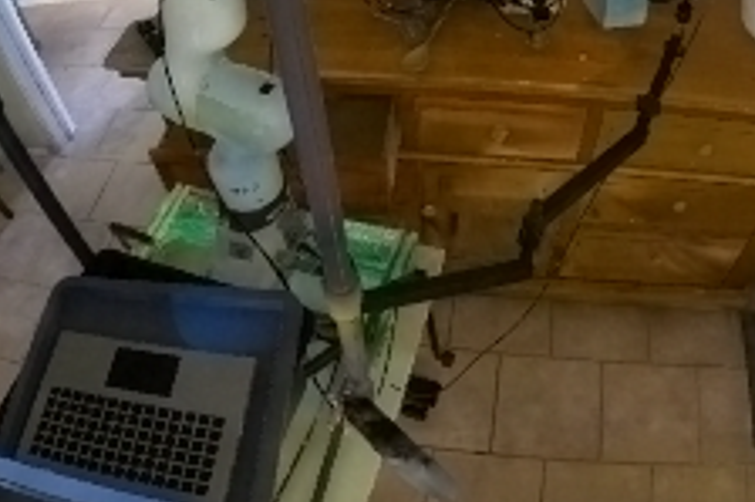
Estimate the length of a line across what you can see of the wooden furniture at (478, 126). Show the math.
True size ≈ 38.7 cm
Edges: (415, 122), (582, 133)
Apparent size = √((582 − 415)² + (133 − 122)²) = 167 px
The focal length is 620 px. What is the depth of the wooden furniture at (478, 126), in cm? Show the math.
Distance from the camera = focal length × true size ÷ apparent size = 620 × 38.7 ÷ 167 = 143.7 cm
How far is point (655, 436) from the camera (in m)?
1.49
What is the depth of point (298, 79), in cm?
46.1
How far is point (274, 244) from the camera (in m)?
1.03
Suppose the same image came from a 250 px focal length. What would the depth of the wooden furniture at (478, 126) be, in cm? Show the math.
Distance from the camera = focal length × true size ÷ apparent size = 250 × 38.7 ÷ 167 = 57.9 cm
